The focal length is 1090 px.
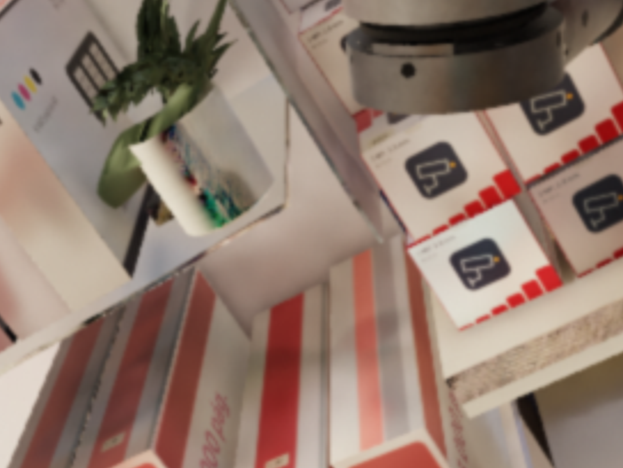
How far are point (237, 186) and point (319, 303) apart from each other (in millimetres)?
412

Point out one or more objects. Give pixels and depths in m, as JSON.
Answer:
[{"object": "green plant", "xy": [204, 191], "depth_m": 0.845}]

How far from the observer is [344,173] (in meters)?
0.955

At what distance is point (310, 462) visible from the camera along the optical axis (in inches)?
38.69

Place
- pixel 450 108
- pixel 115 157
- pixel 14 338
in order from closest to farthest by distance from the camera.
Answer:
pixel 450 108 < pixel 115 157 < pixel 14 338

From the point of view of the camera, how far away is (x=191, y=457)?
1.020 m

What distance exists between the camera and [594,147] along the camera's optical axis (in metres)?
0.894

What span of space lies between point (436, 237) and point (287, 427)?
0.255 m

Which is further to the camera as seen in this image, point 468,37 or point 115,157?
point 115,157

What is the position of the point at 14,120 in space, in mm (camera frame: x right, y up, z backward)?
(-230, 88, -823)

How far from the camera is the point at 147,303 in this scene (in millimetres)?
1256

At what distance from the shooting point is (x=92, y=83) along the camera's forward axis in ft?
3.400

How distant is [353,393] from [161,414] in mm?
181

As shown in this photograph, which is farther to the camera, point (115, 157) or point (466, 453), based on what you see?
point (466, 453)

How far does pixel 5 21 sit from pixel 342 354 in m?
0.458

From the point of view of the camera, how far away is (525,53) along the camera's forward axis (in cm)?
36.2

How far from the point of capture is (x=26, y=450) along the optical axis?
1.103 meters

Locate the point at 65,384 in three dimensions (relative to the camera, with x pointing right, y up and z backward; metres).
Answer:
(-0.276, -0.169, -1.195)
